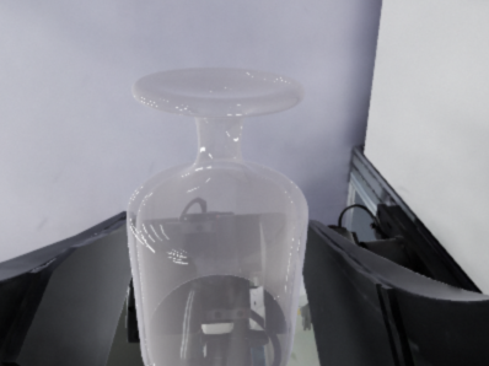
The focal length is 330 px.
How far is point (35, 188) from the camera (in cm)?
73.4
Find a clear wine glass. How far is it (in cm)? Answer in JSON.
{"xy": [188, 264], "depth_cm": 9.6}
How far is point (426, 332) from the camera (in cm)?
6.3
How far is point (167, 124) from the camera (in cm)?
68.8
